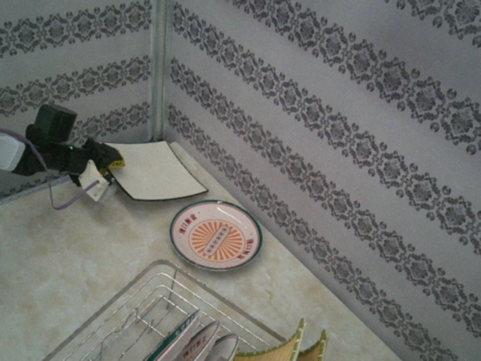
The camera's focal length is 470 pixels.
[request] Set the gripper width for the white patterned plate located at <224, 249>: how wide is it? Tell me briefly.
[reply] Close to 20.0 cm.
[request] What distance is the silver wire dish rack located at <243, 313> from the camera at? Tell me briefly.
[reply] Its depth is about 79.2 cm.
